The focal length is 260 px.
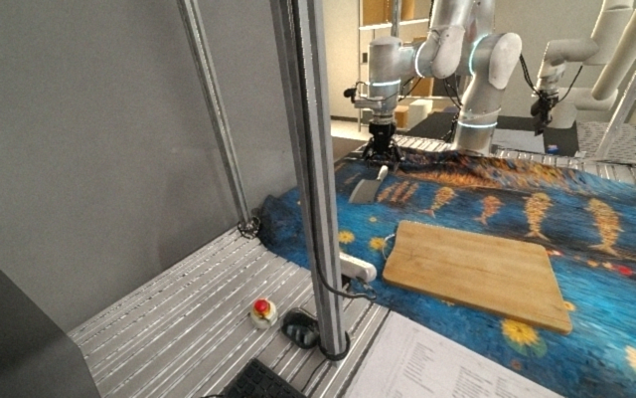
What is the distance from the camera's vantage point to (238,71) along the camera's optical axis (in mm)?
741

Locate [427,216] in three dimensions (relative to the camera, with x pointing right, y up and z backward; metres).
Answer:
(0.334, -0.053, -0.786)

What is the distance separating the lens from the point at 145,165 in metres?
0.614

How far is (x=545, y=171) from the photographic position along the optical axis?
0.882 m

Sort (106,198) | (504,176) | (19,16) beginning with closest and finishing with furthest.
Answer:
(19,16)
(106,198)
(504,176)

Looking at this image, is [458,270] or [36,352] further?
[458,270]

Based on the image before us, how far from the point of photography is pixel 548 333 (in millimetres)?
461

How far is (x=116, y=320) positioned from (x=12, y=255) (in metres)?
0.229

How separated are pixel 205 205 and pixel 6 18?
495 millimetres

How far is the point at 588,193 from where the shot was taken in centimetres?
80.9

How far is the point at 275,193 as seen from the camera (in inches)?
38.89

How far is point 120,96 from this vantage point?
544 millimetres

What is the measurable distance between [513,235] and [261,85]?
33.03 inches

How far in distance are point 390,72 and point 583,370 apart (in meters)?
0.770

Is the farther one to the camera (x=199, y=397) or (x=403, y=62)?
(x=403, y=62)

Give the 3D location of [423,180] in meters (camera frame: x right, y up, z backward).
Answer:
(0.401, 0.070, -0.978)

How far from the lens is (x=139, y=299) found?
61.6cm
